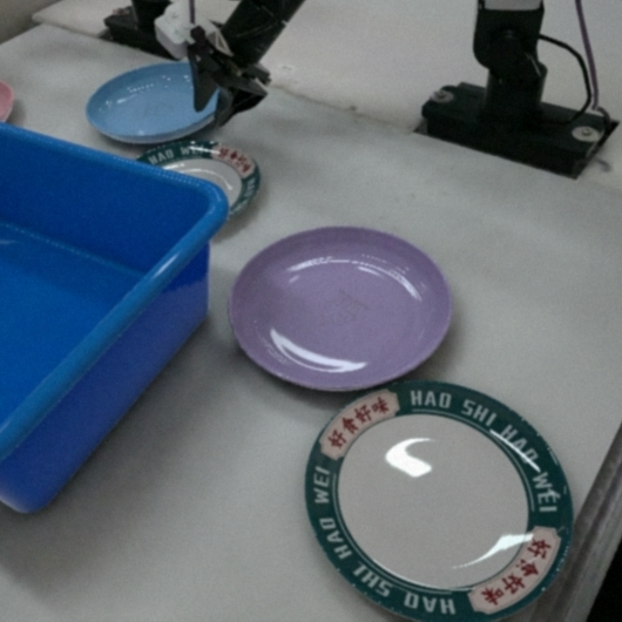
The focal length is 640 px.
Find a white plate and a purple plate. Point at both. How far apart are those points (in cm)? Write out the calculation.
White plate: at (424, 518), depth ≈ 44.9 cm
Purple plate: at (344, 318), depth ≈ 58.4 cm
Gap across the image ≈ 13.8 cm
Depth gap = 58.4 - 44.9 = 13.5 cm
Distance = sqrt(gap across the image^2 + depth gap^2) = sqrt(13.8^2 + 13.5^2) = 19.3 cm
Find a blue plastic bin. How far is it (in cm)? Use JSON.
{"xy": [19, 250], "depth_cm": 70.4}
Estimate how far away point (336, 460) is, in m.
0.482
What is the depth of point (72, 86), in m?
0.985
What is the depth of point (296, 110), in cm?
86.4
